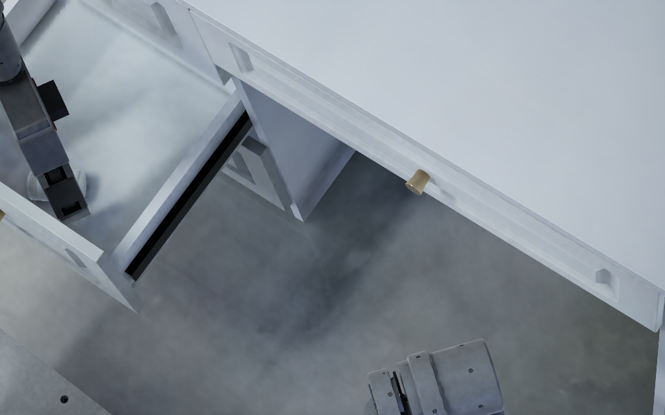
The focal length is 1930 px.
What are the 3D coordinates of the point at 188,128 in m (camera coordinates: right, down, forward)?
(-0.186, -0.103, 2.492)

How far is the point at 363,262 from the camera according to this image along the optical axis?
2746mm

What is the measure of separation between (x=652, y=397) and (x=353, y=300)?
438 millimetres

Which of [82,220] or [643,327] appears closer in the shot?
[82,220]

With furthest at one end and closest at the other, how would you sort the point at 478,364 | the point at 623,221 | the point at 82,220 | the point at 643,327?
the point at 643,327, the point at 82,220, the point at 623,221, the point at 478,364

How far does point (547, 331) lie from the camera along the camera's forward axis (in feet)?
8.784

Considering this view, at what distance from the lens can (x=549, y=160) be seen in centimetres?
196.1

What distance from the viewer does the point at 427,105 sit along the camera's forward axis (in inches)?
78.74

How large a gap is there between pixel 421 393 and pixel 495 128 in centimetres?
42.8

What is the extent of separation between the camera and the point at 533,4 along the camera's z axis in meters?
2.023

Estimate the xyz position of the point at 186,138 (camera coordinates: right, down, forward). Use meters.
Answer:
(-0.189, -0.089, 2.488)

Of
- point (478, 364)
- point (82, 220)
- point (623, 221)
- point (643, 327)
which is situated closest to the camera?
point (478, 364)

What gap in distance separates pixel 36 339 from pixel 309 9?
0.914m

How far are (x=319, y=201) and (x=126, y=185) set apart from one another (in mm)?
395

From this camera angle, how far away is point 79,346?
275.9cm

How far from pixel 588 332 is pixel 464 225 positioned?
0.235m

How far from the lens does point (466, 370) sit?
1.645 meters

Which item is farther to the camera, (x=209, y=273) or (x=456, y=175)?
(x=209, y=273)

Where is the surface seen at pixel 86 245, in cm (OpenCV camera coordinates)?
(-28.9, 4.5, 225.9)

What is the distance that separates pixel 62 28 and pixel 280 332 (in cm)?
53.0

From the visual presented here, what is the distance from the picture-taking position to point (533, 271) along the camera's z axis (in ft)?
8.889

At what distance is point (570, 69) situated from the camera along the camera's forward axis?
199.2 centimetres

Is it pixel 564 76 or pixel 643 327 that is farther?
pixel 643 327
